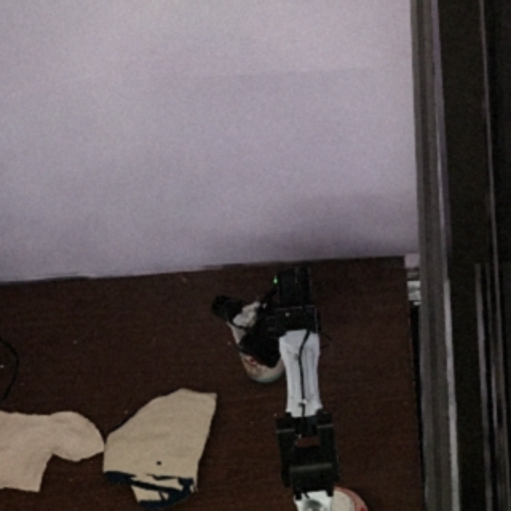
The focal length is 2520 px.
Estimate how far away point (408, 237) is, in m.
4.55
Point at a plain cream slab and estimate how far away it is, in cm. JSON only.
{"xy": [10, 463], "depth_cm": 441.4}
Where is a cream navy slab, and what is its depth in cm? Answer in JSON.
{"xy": [170, 457], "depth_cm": 438.5}
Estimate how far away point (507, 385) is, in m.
4.44
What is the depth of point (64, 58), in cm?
408.8
